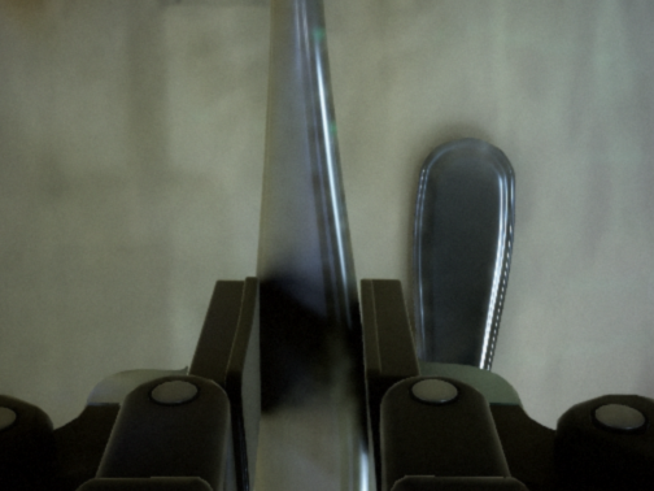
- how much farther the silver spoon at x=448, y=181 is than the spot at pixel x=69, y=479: 10.2 centimetres.
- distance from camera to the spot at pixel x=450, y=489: 7.6 centimetres.
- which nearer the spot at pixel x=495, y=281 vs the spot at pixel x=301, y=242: The spot at pixel x=301, y=242.
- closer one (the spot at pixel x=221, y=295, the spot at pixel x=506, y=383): The spot at pixel x=506, y=383.
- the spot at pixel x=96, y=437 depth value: 10.2 centimetres.
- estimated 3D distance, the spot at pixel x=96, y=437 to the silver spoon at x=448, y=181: 11.3 centimetres.
